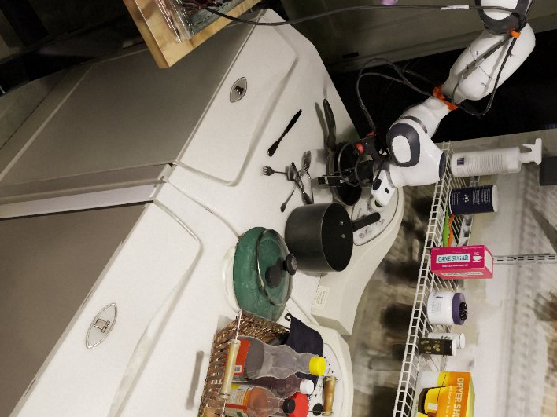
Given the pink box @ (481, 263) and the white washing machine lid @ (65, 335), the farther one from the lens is the pink box.
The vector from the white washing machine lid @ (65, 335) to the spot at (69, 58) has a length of 0.97 meters.
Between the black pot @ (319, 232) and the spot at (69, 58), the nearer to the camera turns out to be the black pot @ (319, 232).
